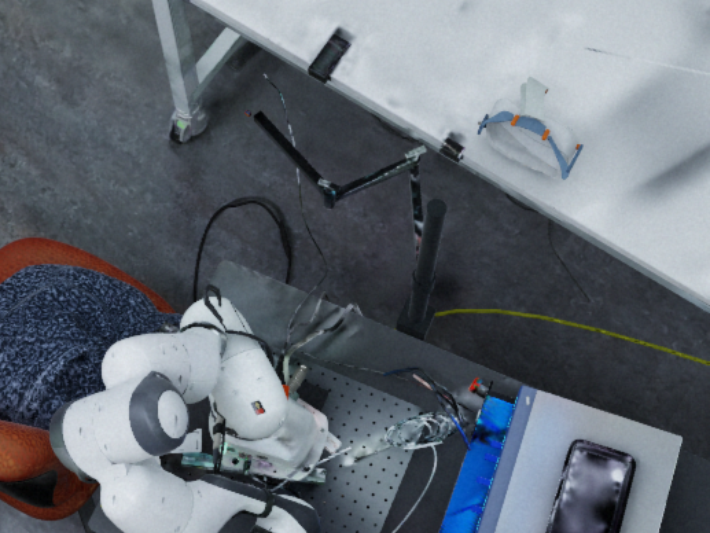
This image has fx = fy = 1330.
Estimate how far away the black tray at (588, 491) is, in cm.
220.5
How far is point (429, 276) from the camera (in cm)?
235.9
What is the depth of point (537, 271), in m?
3.426
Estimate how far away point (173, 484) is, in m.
1.906
